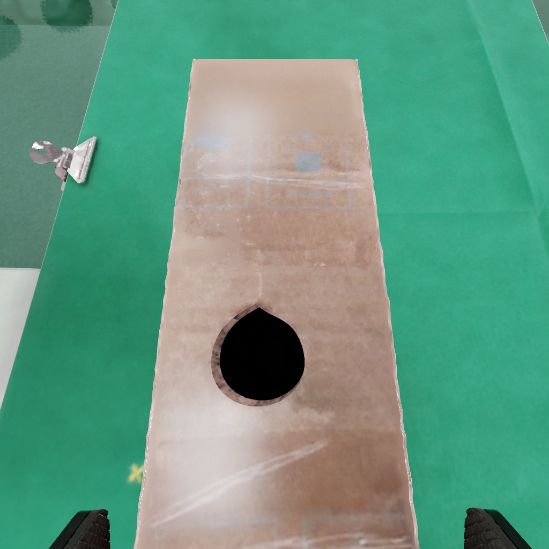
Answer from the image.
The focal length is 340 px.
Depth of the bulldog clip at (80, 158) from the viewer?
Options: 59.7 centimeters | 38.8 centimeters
38.8 centimeters
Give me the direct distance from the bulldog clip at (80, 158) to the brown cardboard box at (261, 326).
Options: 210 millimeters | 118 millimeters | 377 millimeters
377 millimeters
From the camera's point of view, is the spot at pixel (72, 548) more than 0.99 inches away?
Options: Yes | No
Yes
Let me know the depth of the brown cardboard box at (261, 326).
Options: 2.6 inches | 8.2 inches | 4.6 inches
4.6 inches
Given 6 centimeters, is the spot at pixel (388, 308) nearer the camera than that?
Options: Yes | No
No
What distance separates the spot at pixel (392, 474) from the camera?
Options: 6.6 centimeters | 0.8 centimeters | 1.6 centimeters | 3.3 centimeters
6.6 centimeters
